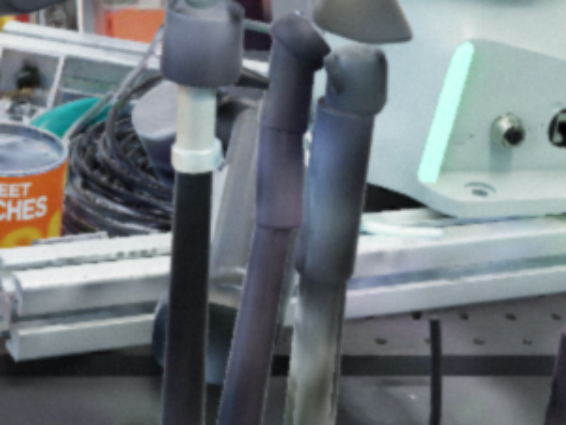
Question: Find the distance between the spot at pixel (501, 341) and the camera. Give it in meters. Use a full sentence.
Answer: The depth at the spot at pixel (501, 341) is 0.928m.

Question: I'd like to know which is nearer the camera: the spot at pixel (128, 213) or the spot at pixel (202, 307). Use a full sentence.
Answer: Comparing how far the spot at pixel (128, 213) and the spot at pixel (202, 307) are from the camera, the nearer is the spot at pixel (202, 307).

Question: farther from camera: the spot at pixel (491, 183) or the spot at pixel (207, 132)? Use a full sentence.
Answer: Of the spot at pixel (491, 183) and the spot at pixel (207, 132), the more distant from the viewpoint is the spot at pixel (491, 183).

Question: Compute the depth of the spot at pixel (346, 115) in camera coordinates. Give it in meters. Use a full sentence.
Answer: Measured from the camera, the spot at pixel (346, 115) is 0.624m away.

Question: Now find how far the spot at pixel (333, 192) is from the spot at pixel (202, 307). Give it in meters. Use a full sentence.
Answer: Taking depth into account, the spot at pixel (202, 307) and the spot at pixel (333, 192) are 0.066m apart.

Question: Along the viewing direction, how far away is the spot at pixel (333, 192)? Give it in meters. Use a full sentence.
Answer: The spot at pixel (333, 192) has a depth from the camera of 0.636m.

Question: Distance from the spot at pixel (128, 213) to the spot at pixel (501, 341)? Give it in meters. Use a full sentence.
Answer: A string stretched from the spot at pixel (501, 341) to the spot at pixel (128, 213) would measure 0.197m.

